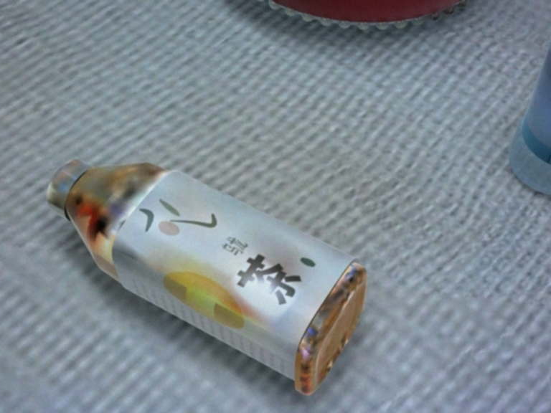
Q1. How long would a straight line from the spot at x=224, y=305 to the drink bottle at x=217, y=257 be? A rough figure will do.
A1. Roughly 1 inch

Q2. does the spot at x=270, y=229 sit further than 30 inches away from the lens
A2. No

Q3. What distance separates the spot at x=270, y=229 from the spot at x=161, y=242? A rough figure will do.
A3. Roughly 2 inches

Q4. I want to know how far the drink bottle at x=217, y=257 is from the camera. A rough figure will do.
A4. Roughly 17 inches

